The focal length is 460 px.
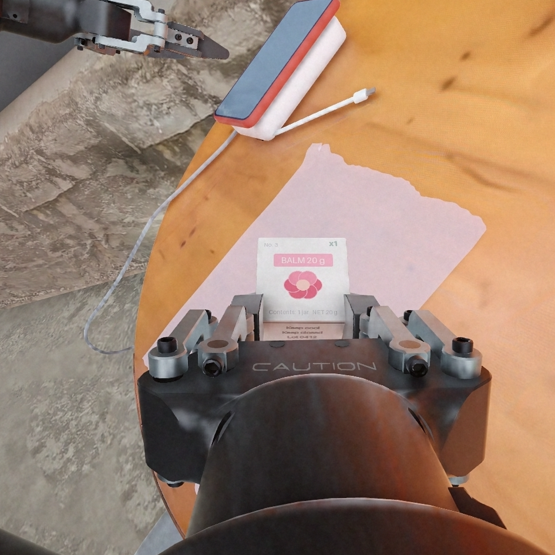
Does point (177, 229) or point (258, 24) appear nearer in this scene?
point (177, 229)

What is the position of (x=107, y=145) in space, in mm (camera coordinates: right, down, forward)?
(-435, -336, 1182)

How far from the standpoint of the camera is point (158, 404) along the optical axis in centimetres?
11.4

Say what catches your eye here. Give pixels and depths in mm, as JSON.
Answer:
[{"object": "red cased phone", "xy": [261, 78], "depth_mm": 483}, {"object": "light grey charging cable", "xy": [208, 161], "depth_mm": 547}]

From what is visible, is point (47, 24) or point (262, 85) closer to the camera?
point (47, 24)

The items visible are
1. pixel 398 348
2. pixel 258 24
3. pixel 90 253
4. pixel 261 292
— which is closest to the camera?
pixel 398 348

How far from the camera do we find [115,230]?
1522 mm

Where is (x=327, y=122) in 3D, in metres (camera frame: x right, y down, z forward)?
(0.049, -0.151, 0.447)

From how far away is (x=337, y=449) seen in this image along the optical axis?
6.8cm

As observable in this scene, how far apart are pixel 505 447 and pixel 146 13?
376 mm

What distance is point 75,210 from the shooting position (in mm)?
1469

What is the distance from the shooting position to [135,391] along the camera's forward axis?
43.2 cm

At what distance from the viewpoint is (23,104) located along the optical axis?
122.6 centimetres

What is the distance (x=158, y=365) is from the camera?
117 mm

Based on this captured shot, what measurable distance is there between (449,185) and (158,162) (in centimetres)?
100.0

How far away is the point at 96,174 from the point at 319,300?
1.240 meters

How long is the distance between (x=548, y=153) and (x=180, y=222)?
14.66 inches

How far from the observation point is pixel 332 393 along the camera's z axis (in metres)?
0.085
